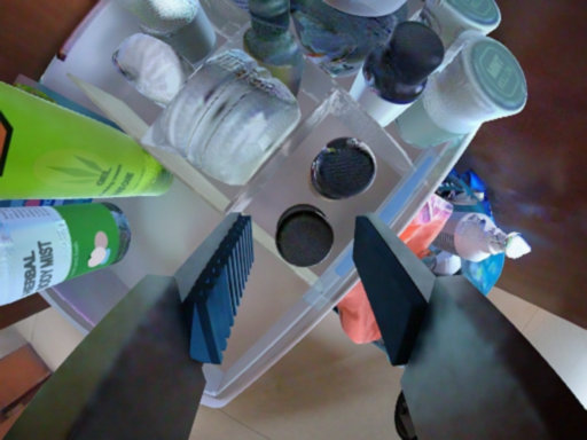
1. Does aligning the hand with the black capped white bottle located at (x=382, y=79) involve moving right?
yes
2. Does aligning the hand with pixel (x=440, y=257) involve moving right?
yes
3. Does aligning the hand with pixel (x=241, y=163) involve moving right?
no
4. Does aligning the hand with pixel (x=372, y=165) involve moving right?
yes
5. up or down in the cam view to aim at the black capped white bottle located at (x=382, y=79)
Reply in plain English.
Go up.
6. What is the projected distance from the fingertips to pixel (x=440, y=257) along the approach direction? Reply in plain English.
Around 17.7 centimeters forward.
